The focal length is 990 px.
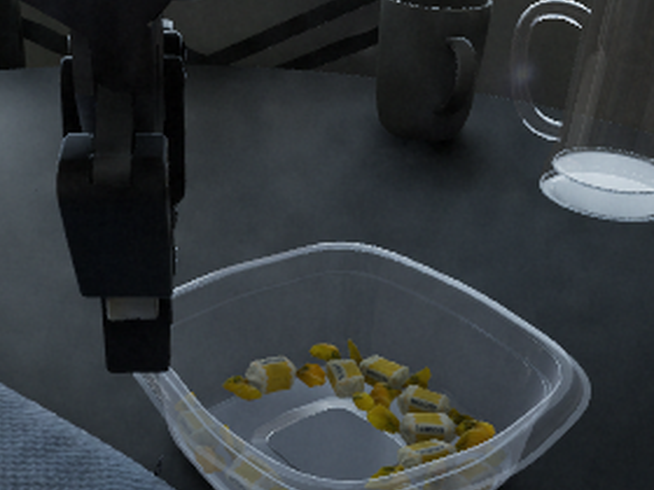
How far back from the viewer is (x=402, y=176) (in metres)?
0.755

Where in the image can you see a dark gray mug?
(412,31)

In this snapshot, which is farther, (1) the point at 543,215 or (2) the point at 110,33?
(1) the point at 543,215

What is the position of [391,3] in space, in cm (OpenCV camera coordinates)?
(4.8, -18.6, 78.2)

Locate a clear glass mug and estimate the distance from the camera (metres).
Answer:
(620,66), 0.671 metres

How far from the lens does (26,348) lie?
0.501 metres

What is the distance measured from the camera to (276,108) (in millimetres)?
876

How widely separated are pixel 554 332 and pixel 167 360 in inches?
11.79

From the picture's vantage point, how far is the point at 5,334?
0.511m

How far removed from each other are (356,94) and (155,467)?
56.4 cm

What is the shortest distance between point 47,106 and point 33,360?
1.321 feet

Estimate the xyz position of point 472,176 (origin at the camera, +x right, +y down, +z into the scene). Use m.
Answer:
(0.109, -0.051, 0.766)

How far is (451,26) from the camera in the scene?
2.531ft

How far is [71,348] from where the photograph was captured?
1.656 feet

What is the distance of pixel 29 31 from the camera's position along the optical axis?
1010 mm

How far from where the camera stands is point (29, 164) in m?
0.722

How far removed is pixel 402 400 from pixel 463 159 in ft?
1.185
